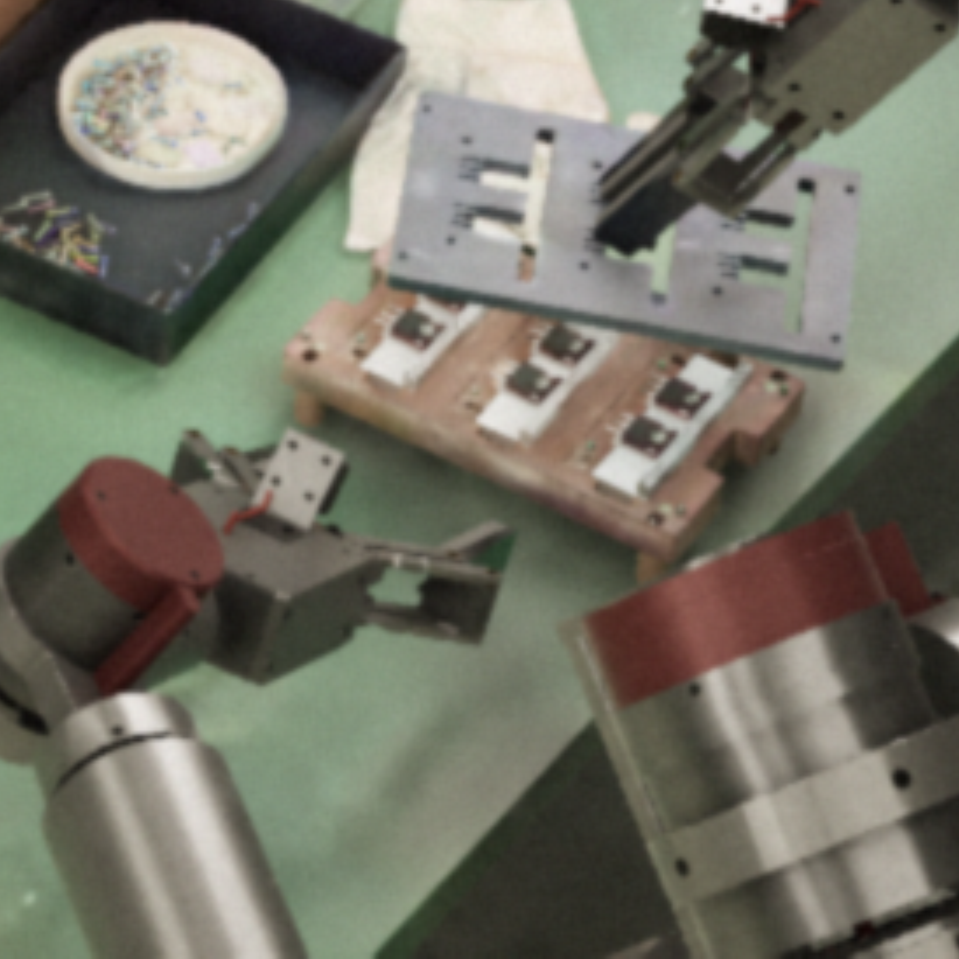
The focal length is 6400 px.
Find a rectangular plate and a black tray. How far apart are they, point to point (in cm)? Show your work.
Rectangular plate: pixel (432, 229), depth ≈ 275.4 cm
Black tray: pixel (19, 99), depth ≈ 296.1 cm
Offset across the image ≈ 19.8 cm
Depth offset = 296.1 - 275.4 = 20.7 cm
Straight-line distance = √(offset across the image² + depth offset²) = √(19.8² + 20.7²) = 28.6 cm
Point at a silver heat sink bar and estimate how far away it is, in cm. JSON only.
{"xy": [561, 358], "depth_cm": 279.8}
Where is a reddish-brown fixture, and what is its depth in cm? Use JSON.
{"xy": [344, 323], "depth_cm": 280.8}
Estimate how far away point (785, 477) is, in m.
2.811
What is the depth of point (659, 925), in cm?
360.7
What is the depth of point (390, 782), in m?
2.661
